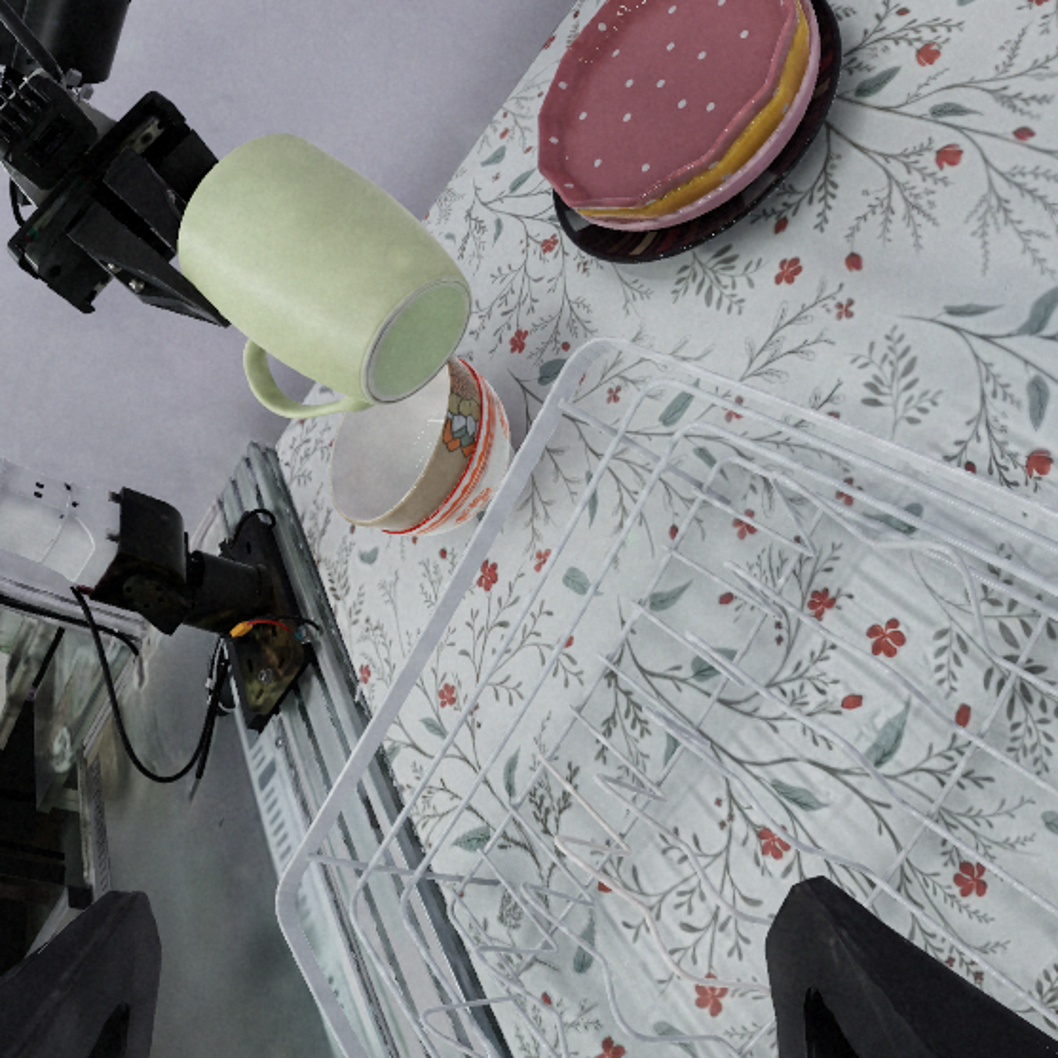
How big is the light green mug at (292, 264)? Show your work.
Physical size ≈ 12.0 cm
Edge pixels: (205, 176), (419, 391)
Size in pixels = √((419 − 205)² + (391 − 176)²) = 303 px
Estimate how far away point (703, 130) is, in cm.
42.2
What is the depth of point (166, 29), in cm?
64.5
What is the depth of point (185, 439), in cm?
85.3
